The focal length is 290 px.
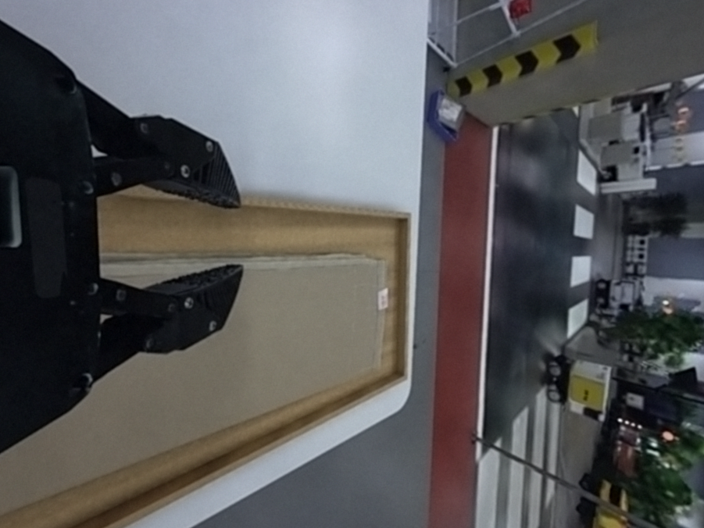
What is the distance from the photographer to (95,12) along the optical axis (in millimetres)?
207

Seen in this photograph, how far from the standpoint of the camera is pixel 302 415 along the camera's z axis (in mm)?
355

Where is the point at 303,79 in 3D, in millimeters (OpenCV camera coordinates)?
(-56, -211, 329)

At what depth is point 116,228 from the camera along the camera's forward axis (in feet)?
0.720

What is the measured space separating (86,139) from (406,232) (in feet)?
1.325

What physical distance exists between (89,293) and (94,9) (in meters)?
0.267

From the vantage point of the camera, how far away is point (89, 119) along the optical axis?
0.089 metres

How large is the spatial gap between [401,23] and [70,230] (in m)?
0.532

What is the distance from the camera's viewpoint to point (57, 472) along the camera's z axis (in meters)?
0.203

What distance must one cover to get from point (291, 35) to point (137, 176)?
30.9cm

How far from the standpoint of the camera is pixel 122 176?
9.3 cm

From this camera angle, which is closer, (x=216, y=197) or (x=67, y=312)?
(x=67, y=312)

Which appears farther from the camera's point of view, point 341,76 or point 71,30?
point 341,76

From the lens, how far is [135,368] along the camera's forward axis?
0.733 feet

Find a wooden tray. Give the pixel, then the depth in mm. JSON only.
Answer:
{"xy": [402, 306], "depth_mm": 458}

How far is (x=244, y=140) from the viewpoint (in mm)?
289

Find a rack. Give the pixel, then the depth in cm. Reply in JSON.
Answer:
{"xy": [444, 27], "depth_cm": 158.7}

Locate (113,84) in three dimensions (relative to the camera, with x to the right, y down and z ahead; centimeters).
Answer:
(-18.2, -13.7, 21.7)

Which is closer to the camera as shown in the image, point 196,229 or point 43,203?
point 43,203
